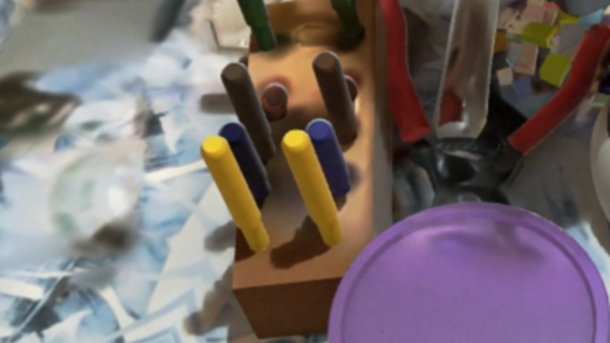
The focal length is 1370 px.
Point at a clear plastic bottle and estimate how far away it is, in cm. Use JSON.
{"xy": [469, 14], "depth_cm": 88.1}
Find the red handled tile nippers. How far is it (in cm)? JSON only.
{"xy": [458, 172], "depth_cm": 84.1}
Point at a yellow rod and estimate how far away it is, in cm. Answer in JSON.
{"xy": [309, 180], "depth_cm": 71.1}
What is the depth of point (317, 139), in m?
0.698
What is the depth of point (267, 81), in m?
0.841
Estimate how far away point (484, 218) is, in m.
0.762
